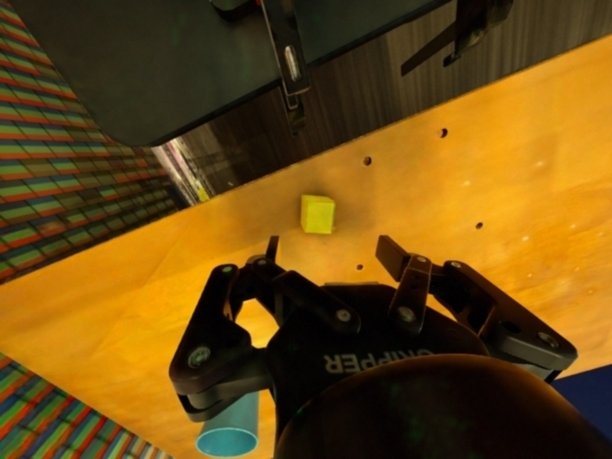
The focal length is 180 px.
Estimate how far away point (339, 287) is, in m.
0.093
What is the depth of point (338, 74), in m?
0.754
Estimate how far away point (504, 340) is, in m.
0.069
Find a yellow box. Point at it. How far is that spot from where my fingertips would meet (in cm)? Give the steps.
Where the fingertips would meet: at (326, 238), depth: about 17.0 cm
Yellow box: at (320, 208), depth: about 17.9 cm
Forward = object depth - fingertip depth = 17.9 - 17.0 = 0.9 cm
Right of the fingertips: about -0.4 cm
Down from the fingertips: about -2.9 cm
Distance = sqrt(forward^2 + right^2 + down^2) = sqrt(0.9^2 + (-0.4)^2 + (-2.9)^2) = 3.1 cm
